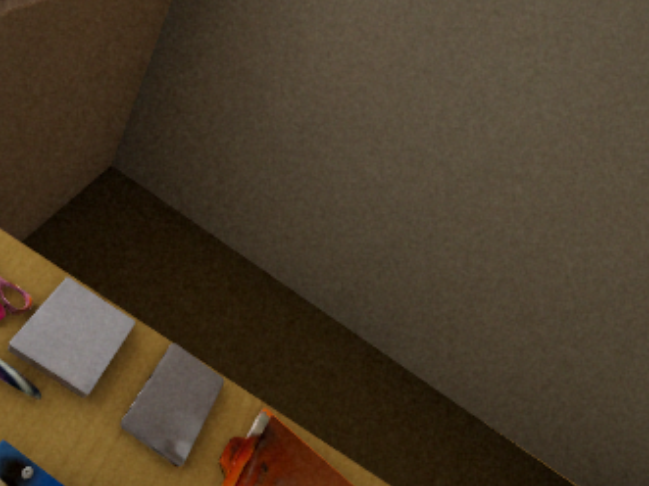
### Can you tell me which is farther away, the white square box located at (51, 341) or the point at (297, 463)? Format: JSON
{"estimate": "point at (297, 463)"}

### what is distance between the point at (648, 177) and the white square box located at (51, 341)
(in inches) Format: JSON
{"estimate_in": 52.2}

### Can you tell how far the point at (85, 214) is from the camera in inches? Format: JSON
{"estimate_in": 52.8}

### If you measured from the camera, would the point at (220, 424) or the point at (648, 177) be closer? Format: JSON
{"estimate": "point at (220, 424)"}

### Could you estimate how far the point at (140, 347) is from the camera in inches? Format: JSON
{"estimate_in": 18.4}

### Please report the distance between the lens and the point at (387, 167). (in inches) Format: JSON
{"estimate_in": 52.8}

